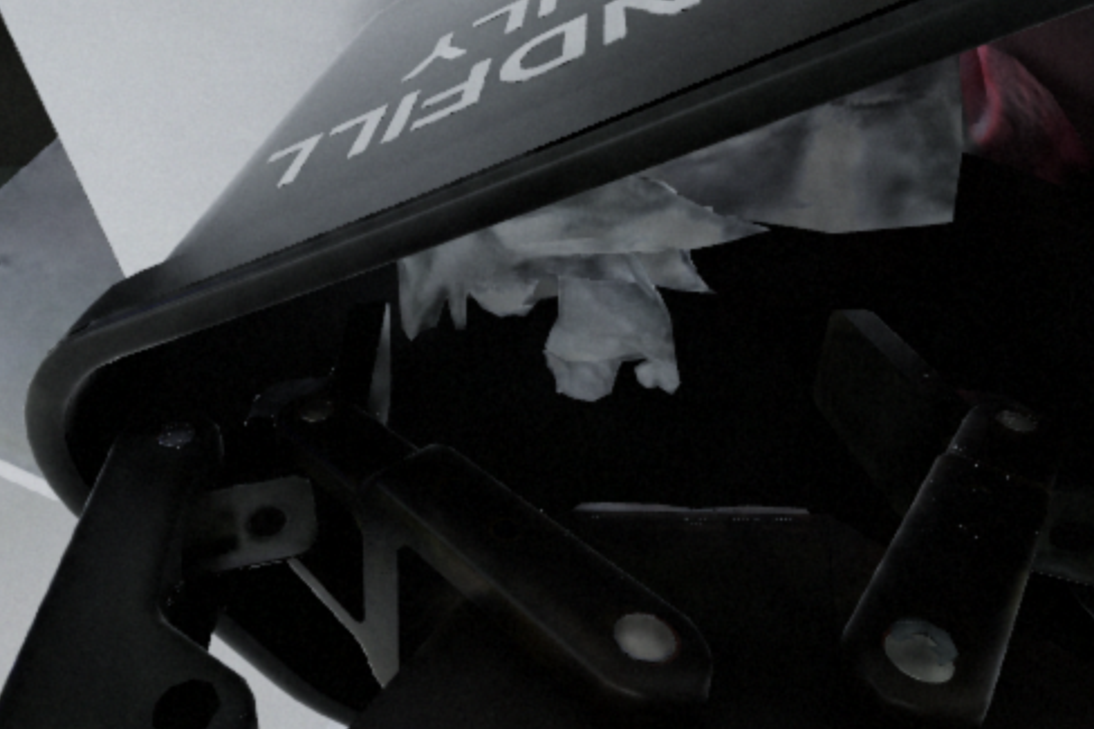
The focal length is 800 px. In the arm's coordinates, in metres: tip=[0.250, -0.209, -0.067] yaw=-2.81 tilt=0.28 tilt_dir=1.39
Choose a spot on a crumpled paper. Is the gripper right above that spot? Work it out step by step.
Crumpled paper: pixel (622, 306)
Going straight down, the gripper lands at: (595, 252)
Offset right in the image ~ 0.008 m
Offset up in the image ~ -0.011 m
Image right, in the arm's axes = (cos(yaw), sin(yaw)) = (cos(-2.81), sin(-2.81)) = (-0.946, -0.326)
Image up, in the arm's axes = (-sin(yaw), cos(yaw)) = (0.326, -0.946)
Move = offset right * image right + offset up * image up = 0.008 * (-0.946, -0.326) + (-0.011) * (0.326, -0.946) = (-0.011, 0.008) m
Goal = tip + move = (0.250, -0.209) + (-0.011, 0.008) = (0.239, -0.201) m
Distance to move = sqrt((-0.011)**2 + 0.008**2) = 0.014 m
Lined up (within 0.02 m)? 0.014 < 0.02, so yes
